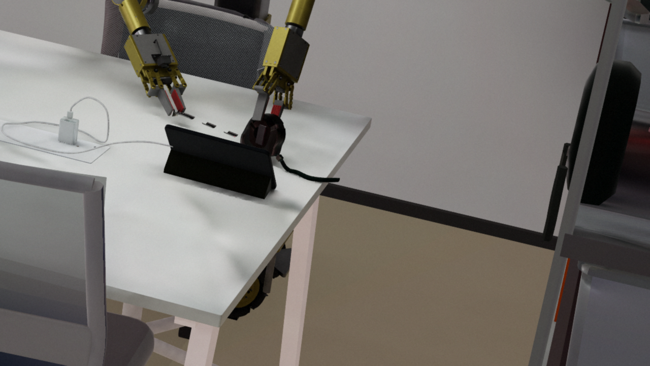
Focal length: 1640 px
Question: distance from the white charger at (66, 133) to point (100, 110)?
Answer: 0.24 m

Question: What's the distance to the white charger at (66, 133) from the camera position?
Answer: 3.46 m

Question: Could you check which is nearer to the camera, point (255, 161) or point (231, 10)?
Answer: Point (255, 161)

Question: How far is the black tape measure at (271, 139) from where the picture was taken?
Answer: 3.52 m

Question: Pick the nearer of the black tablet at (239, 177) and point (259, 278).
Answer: The black tablet at (239, 177)

